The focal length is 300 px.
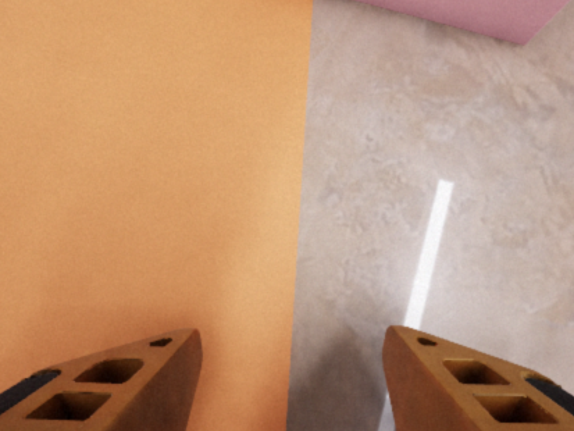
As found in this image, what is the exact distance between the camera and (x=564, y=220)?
117 millimetres

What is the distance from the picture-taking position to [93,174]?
120 millimetres

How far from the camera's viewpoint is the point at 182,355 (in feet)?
0.26

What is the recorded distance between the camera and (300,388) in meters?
0.10

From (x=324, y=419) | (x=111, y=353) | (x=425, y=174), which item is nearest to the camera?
(x=111, y=353)

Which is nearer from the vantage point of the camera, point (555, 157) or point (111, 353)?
point (111, 353)

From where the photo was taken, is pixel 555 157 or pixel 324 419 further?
pixel 555 157

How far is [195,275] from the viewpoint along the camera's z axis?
0.364ft

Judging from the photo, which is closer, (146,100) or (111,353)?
(111,353)

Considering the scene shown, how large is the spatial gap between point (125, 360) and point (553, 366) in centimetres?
14.1

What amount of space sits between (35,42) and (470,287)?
201 millimetres

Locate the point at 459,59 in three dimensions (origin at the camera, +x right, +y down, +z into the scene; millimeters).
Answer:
(75, -67, 133)

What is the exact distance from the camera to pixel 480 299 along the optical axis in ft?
0.36

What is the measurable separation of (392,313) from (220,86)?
0.11 meters

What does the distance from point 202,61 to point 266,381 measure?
0.13 m

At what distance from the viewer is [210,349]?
0.345 ft

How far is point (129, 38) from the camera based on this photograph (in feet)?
0.44

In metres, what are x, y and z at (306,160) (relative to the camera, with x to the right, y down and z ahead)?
(0.008, -0.022, 0.122)

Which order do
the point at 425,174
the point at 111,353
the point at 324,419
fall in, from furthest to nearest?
the point at 425,174, the point at 324,419, the point at 111,353

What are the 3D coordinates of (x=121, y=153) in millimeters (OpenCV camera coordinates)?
(-64, -24, 122)

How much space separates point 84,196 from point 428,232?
0.13 meters

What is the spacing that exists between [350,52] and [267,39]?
36mm

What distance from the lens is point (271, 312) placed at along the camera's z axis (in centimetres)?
10.8
